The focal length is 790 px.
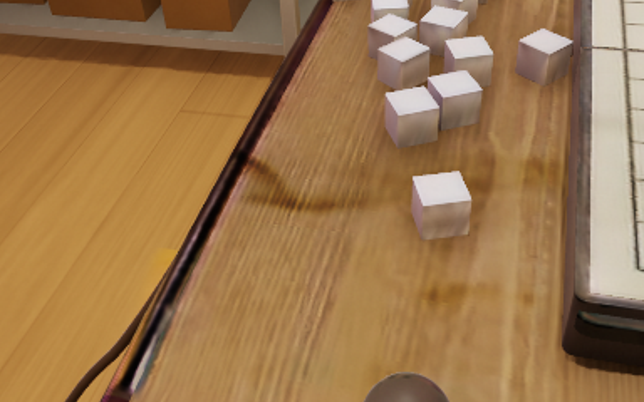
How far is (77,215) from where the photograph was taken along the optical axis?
137.9cm

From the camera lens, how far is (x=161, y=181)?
1442 millimetres

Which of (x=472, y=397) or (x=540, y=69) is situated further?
(x=540, y=69)

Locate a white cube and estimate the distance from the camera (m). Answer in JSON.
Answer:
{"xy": [451, 210], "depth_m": 0.175}

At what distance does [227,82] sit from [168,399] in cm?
159.0

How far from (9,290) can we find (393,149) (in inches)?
45.85

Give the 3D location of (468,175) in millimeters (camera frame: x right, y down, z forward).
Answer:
(37, -6, 198)

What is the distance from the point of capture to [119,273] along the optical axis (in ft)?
4.131

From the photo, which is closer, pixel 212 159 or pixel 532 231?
pixel 532 231

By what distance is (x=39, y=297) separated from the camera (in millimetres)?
1227

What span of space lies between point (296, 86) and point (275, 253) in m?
0.073

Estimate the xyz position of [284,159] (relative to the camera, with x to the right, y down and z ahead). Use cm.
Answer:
(-1.0, -1.1, 20.7)

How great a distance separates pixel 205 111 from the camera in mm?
1619

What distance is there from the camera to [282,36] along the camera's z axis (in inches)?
63.79

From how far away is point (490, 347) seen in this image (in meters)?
0.155

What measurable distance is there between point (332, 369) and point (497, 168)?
75 mm

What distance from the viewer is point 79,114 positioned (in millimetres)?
1633

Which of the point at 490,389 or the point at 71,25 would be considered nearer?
the point at 490,389
